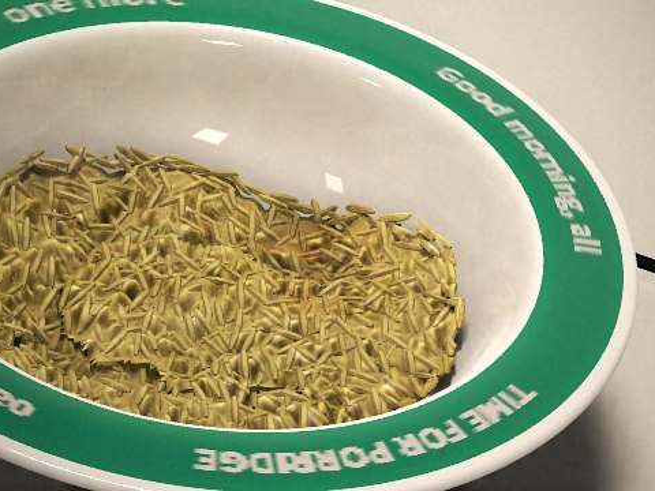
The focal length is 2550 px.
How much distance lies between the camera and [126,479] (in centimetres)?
43.3

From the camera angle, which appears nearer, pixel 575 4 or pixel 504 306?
pixel 504 306

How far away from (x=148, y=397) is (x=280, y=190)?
8.0cm

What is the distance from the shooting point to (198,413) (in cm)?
48.8

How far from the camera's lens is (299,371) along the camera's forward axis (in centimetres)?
50.2

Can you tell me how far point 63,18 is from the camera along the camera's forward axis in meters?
0.541

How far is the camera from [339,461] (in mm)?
444

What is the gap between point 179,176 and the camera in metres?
0.548

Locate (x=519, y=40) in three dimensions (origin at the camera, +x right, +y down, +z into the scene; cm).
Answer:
(4.9, -5.2, 65.0)

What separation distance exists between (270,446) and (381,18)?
0.145 metres

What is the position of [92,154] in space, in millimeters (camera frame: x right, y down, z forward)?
(-50, -19, 540)

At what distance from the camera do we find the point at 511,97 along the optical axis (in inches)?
21.38

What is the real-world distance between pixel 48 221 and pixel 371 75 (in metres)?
0.076

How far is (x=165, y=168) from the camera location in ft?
1.804

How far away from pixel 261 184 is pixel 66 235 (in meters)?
0.048

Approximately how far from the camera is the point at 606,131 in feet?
2.045

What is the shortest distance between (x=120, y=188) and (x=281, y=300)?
1.78 inches

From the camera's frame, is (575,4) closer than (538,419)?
No

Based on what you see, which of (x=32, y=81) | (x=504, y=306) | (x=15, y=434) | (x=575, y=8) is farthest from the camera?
(x=575, y=8)

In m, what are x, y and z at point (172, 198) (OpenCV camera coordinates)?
(-0.033, -0.010, 0.541)

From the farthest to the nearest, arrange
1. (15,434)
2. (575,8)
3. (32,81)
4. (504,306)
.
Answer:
(575,8), (32,81), (504,306), (15,434)

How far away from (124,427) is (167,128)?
0.123 m
